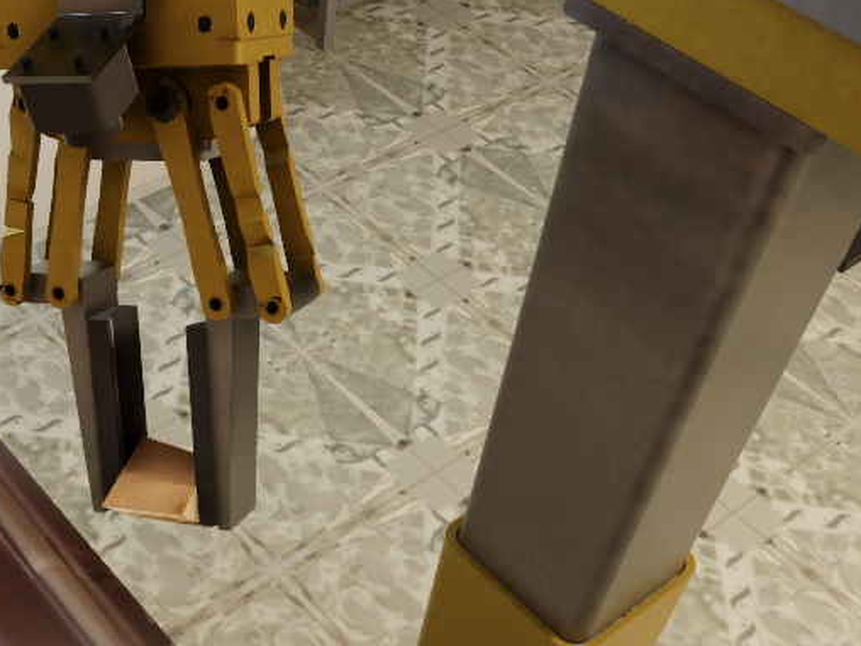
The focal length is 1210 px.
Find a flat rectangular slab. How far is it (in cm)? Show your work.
Position in the image: (156, 468)
Edge pixels: (156, 520), (180, 447)
Apparent span = √((180 − 156)² + (520 − 447)²) = 77 px
Real span ≈ 2.6 cm
Depth = focal length × real span ÷ apparent span = 1210 × 2.6 ÷ 77 = 40.9 cm
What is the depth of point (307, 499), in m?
2.020
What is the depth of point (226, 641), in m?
1.840
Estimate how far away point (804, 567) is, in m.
1.964
